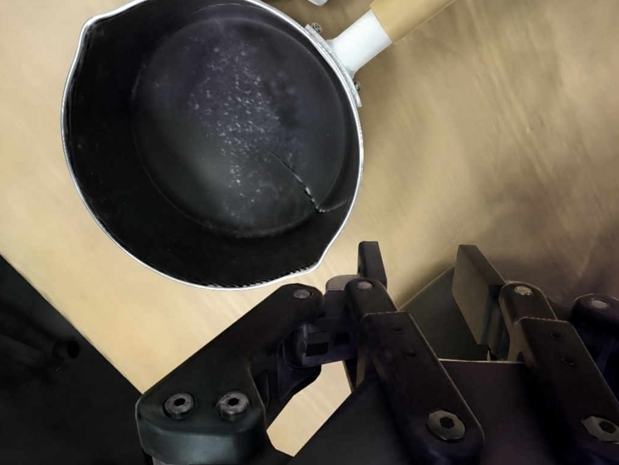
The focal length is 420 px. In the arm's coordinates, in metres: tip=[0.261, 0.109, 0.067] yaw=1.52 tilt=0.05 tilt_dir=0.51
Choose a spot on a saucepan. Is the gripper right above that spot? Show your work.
Saucepan: pixel (197, 134)
Spot straight below the gripper: (376, 168)
Offset right in the image: about -0.129 m
Offset up in the image: about 0.022 m
Image right, in the arm's axes = (cos(yaw), sin(yaw)) = (cos(1.52), sin(1.52)) = (0.051, 0.999)
Image up, in the arm's axes = (-sin(yaw), cos(yaw)) = (-0.999, 0.051)
Move = offset right * image right + offset up * image up = -0.129 * (0.051, 0.999) + 0.022 * (-0.999, 0.051) = (-0.029, -0.128) m
Goal = tip + move = (0.261, 0.109) + (-0.029, -0.128) = (0.232, -0.019) m
Length of the move = sqrt((-0.029)^2 + (-0.128)^2) = 0.131 m
Lined up (within 0.02 m)? 0.131 >= 0.02, so no
